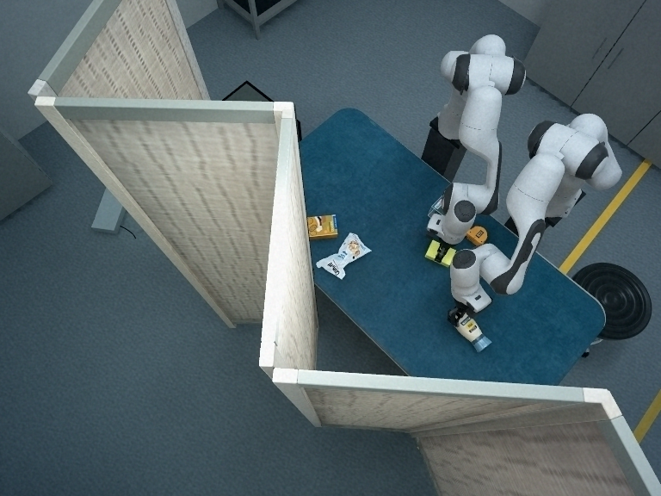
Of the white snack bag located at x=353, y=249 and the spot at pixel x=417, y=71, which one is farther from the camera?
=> The spot at pixel x=417, y=71.
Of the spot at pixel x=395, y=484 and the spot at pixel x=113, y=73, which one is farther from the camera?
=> The spot at pixel x=395, y=484.
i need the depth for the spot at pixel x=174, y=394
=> 2.34 m.
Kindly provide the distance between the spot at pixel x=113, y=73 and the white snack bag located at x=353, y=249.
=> 1.03 m.
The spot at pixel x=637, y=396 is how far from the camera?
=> 2.33 m.
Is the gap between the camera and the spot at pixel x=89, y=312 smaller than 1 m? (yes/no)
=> No.
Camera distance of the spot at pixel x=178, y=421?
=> 2.29 m.
